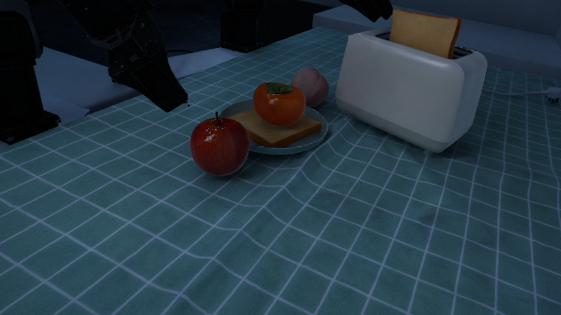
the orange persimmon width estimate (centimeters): 8.2
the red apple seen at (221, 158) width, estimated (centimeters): 7.7
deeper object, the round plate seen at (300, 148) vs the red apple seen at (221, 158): round plate
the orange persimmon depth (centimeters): 59.4
